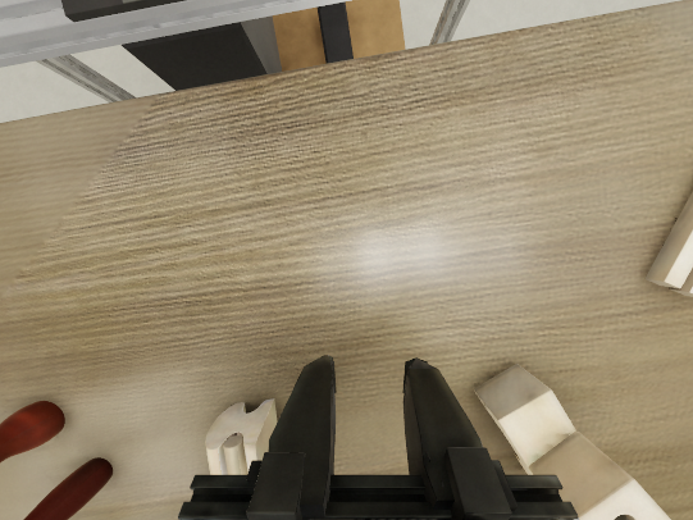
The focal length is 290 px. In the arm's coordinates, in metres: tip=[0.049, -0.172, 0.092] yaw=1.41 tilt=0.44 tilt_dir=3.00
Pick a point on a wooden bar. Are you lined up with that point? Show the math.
Wooden bar: at (685, 226)
Going straight down, the gripper lands at: (364, 330)
Offset right in the image ~ 0.166 m
Offset up in the image ~ 0.059 m
Image right, in the arm's axes = (cos(yaw), sin(yaw)) = (cos(1.41), sin(1.41)) = (0.160, 0.987)
Image up, in the arm's axes = (-sin(yaw), cos(yaw)) = (-0.987, 0.160)
Move = offset right * image right + offset up * image up = 0.166 * (0.160, 0.987) + 0.059 * (-0.987, 0.160) = (-0.032, 0.173) m
Target = tip + move = (0.049, -0.172) + (-0.032, 0.173) = (0.017, 0.001) m
Distance to move = sqrt((-0.032)**2 + 0.173**2) = 0.176 m
Lined up (within 0.02 m)? 0.176 >= 0.02, so no
